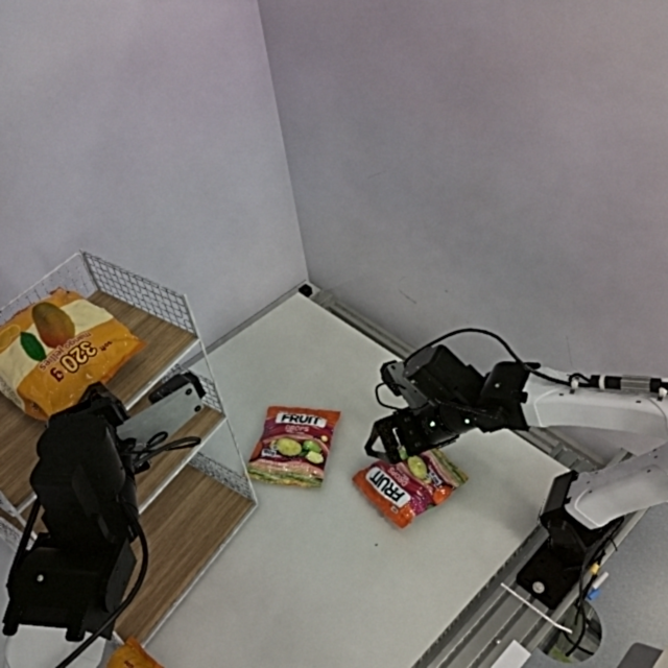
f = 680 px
the white wire shelf at x=146, y=502–point x=481, y=484 distance (cm) = 55.9
the white wire shelf at x=146, y=502 camera range (cm) = 91.1
point x=150, y=7 depth from viewpoint (cm) = 102.7
point x=300, y=243 rearward offset from point x=471, y=260 (cm) = 35.9
point x=371, y=599 depth (cm) = 103.8
point x=529, y=205 depth estimate (cm) = 99.5
point x=170, y=572 z-depth (cm) = 108.5
point x=481, y=484 depth (from camera) (cm) = 115.8
